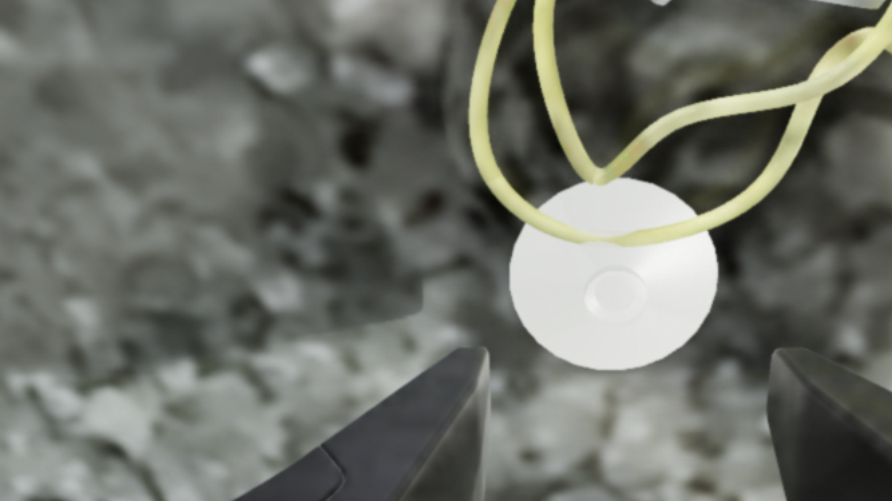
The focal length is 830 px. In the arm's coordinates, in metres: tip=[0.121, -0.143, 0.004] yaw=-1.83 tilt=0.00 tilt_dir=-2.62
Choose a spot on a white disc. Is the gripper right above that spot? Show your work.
White disc: at (609, 302)
Going straight down, the gripper lands at: (618, 326)
Offset right in the image ≈ -0.002 m
Offset up in the image ≈ 0.006 m
Image right, in the arm's axes = (cos(yaw), sin(yaw)) = (cos(-1.83), sin(-1.83)) = (-0.256, -0.967)
Image up, in the arm's axes = (-sin(yaw), cos(yaw)) = (0.967, -0.256)
Move = offset right × image right + offset up × image up = -0.002 × (-0.256, -0.967) + 0.006 × (0.967, -0.256) = (0.006, 0.000) m
Target = tip + move = (0.121, -0.143) + (0.006, 0.000) = (0.127, -0.143) m
Length of the move = √(0.006² + 0.000²) = 0.006 m
Lined up (within 0.02 m)? 0.006 < 0.02, so yes
